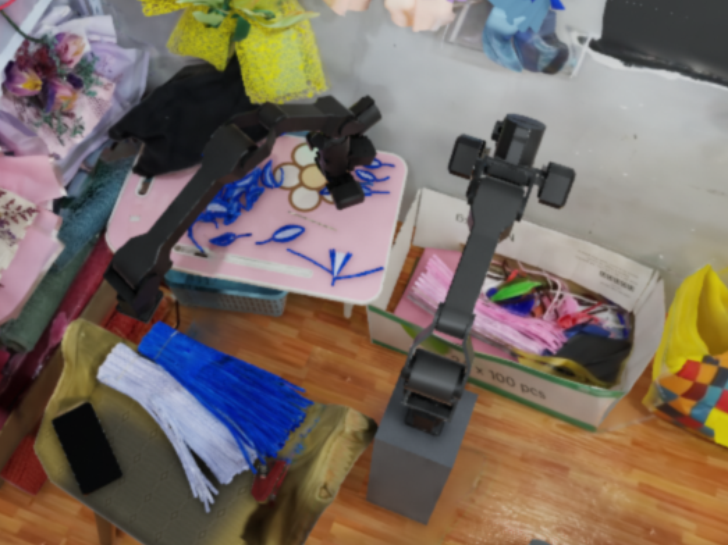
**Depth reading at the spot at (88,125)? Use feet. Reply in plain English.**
I'd say 6.0 ft.

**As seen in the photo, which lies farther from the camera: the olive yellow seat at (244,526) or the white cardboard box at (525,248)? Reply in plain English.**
The white cardboard box is farther.

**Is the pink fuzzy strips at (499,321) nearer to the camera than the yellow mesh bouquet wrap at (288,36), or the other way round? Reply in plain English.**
the yellow mesh bouquet wrap

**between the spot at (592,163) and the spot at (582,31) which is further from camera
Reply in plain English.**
The spot at (592,163) is farther.

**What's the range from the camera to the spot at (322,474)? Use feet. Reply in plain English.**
Roughly 4.9 ft from the viewpoint.

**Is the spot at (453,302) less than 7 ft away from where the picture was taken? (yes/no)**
yes

